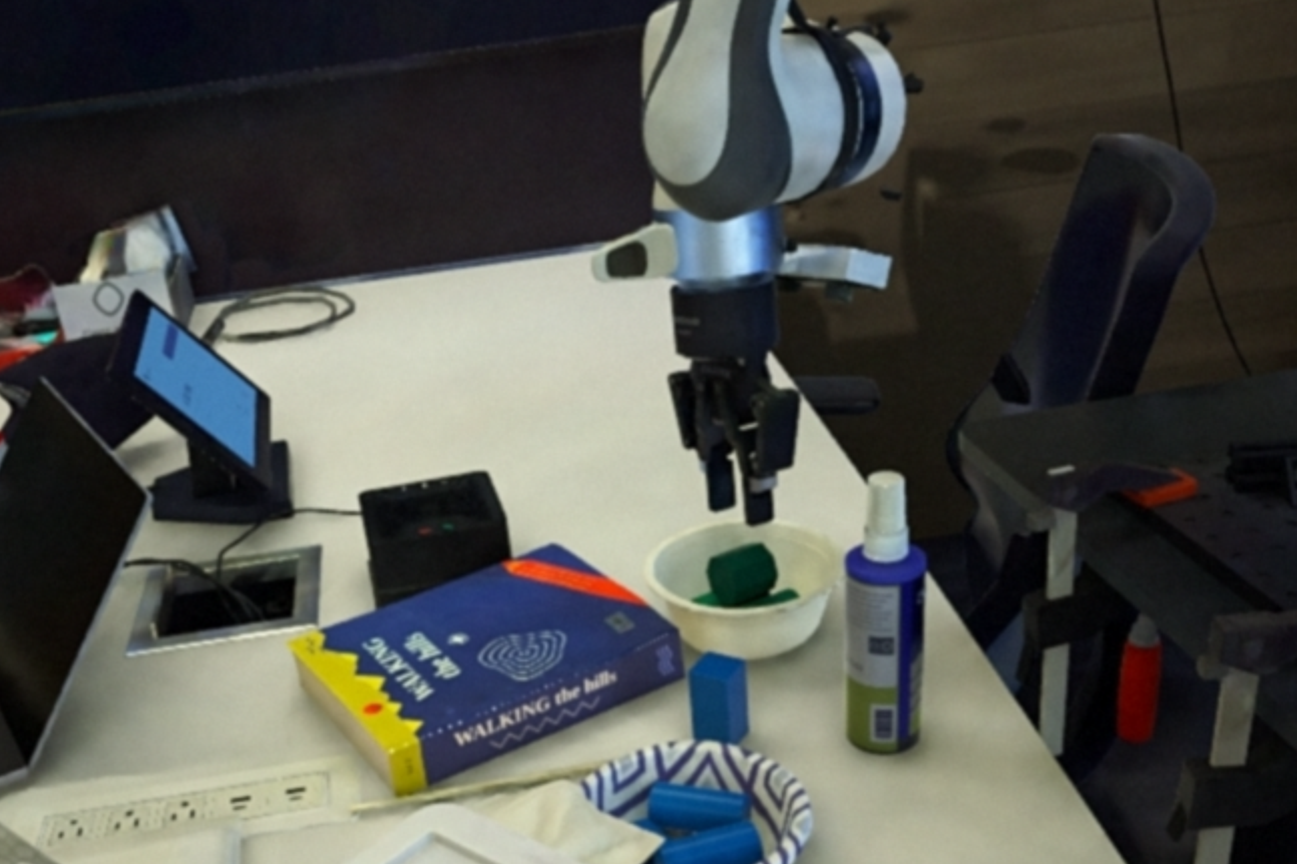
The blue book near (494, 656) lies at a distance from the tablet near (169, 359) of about 0.6m.
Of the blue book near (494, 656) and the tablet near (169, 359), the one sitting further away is the tablet.
